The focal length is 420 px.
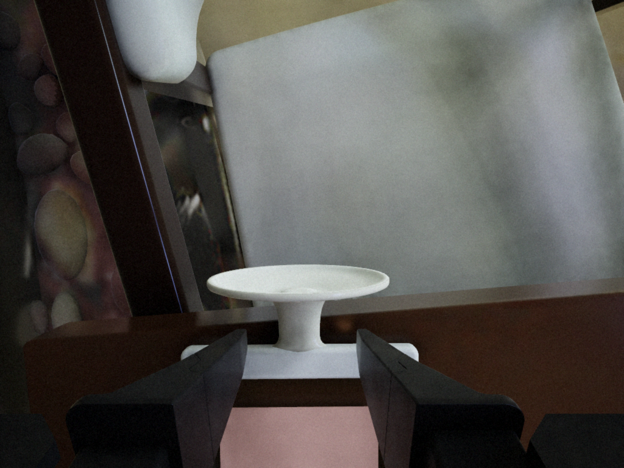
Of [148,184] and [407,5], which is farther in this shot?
[407,5]

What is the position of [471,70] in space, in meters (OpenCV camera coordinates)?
(0.211, -0.216, 0.553)

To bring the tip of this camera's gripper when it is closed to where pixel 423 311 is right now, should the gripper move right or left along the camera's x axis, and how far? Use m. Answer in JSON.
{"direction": "right", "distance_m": 0.062}

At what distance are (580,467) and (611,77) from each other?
0.643m

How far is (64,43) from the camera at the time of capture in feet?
0.804

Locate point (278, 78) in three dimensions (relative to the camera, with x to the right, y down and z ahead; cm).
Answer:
(-4.4, -20.7, 55.9)

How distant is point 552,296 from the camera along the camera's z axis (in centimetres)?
21.9

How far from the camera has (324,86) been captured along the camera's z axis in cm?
55.5

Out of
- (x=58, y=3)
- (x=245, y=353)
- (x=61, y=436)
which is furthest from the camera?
(x=58, y=3)

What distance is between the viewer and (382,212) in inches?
21.64

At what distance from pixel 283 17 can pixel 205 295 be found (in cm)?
63.9

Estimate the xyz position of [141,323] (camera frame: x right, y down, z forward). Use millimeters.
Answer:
(-95, 50, 233)

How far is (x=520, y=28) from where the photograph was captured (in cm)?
55.7

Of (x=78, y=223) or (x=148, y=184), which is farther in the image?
(x=78, y=223)

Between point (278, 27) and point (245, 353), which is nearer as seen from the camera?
point (245, 353)

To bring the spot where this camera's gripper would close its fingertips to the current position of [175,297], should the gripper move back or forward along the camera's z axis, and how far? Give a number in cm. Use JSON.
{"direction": "forward", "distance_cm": 9.4}

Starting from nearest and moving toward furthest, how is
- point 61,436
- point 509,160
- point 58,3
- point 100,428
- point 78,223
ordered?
1. point 100,428
2. point 61,436
3. point 58,3
4. point 509,160
5. point 78,223

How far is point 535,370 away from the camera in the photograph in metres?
0.217

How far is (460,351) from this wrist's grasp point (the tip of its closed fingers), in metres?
0.090

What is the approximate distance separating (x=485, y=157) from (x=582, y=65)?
0.183m

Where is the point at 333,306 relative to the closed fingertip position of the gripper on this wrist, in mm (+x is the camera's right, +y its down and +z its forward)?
(17, -3, 54)

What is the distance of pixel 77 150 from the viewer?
2.968ft

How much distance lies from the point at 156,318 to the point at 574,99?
0.587 m

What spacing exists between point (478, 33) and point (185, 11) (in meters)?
0.410

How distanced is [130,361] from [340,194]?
378 mm

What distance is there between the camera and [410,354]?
0.205m

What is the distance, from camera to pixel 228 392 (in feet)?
0.505
